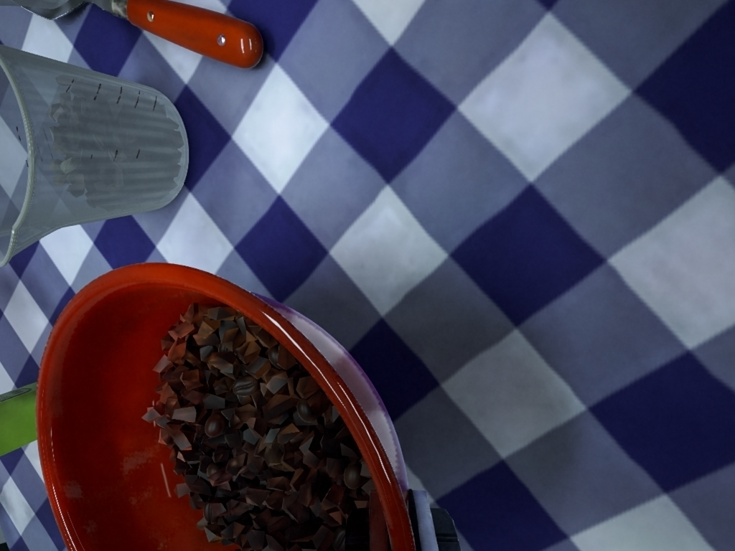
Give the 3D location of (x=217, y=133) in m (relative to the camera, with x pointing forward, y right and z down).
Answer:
(0.248, -0.078, -0.073)

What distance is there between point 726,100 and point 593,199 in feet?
0.155

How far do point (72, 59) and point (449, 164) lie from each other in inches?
9.69

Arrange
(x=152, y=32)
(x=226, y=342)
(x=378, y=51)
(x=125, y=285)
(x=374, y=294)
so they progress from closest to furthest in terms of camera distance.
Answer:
(x=125, y=285)
(x=226, y=342)
(x=378, y=51)
(x=374, y=294)
(x=152, y=32)

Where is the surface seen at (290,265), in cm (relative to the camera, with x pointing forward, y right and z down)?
(24.2, -3.9, -0.5)

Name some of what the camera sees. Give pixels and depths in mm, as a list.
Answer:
- coffee bean (240,388): 181 mm

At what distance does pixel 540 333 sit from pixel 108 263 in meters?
0.264

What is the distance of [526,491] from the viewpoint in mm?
205

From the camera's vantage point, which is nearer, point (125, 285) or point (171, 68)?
point (125, 285)

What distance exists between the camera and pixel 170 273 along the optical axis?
0.143 meters

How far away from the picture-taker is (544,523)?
20.4 centimetres

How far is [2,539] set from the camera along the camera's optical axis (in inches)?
45.96

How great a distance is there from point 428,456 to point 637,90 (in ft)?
0.564

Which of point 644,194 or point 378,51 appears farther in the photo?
point 378,51

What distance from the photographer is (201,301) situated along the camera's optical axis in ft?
0.608

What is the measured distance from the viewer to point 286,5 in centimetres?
21.6

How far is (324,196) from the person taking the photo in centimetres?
22.5

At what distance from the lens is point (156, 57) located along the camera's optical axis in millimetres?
258
